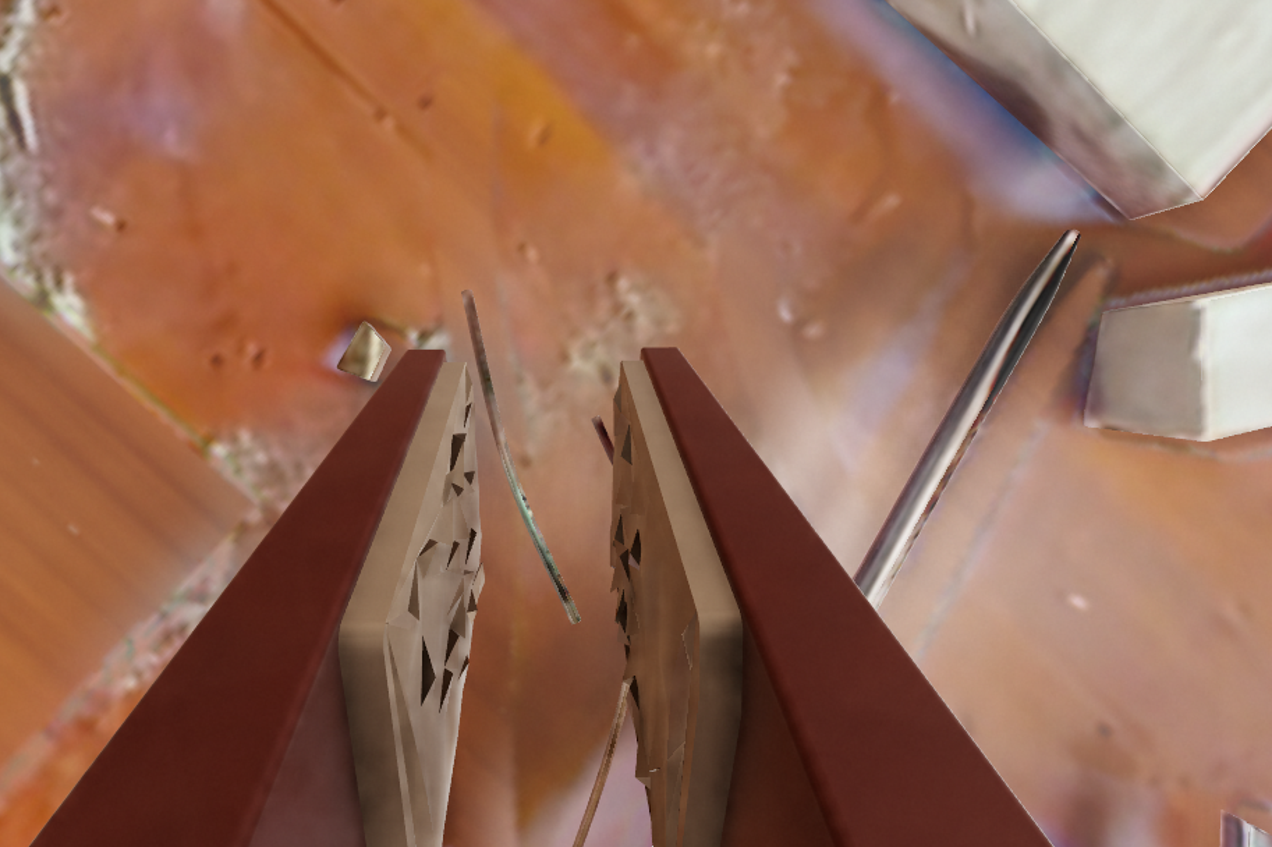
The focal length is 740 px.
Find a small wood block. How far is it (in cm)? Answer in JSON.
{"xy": [1198, 342], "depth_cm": 9.6}
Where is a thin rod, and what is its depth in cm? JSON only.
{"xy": [472, 330], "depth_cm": 9.9}
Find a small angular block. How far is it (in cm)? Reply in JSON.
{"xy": [367, 340], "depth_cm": 9.7}
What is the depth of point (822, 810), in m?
0.024
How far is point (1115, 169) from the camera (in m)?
0.097
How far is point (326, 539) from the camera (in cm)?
3.8
